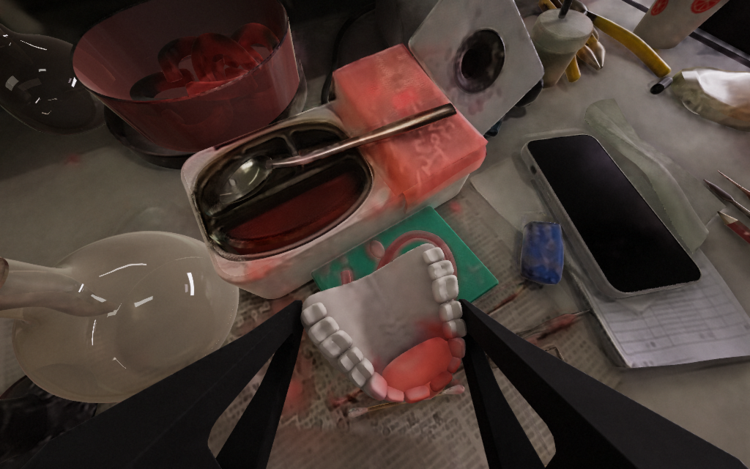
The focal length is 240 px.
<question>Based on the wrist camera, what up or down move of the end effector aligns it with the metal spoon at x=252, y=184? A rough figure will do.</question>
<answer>Up by 0.04 meters</answer>
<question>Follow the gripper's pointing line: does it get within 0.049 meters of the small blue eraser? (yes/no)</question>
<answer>No</answer>
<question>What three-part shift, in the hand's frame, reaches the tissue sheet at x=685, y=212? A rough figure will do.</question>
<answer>Right by 0.24 meters, up by 0.02 meters, forward by 0.09 meters</answer>
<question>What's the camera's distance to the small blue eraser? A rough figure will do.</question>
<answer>About 0.18 meters</answer>
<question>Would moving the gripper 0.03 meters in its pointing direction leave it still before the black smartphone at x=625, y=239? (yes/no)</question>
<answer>Yes</answer>
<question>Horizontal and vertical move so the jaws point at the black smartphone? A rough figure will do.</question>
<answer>Right by 0.18 meters, up by 0.00 meters</answer>
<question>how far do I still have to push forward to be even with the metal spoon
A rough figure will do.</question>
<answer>About 0.08 meters</answer>
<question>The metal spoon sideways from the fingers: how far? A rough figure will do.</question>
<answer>Left by 0.09 meters</answer>
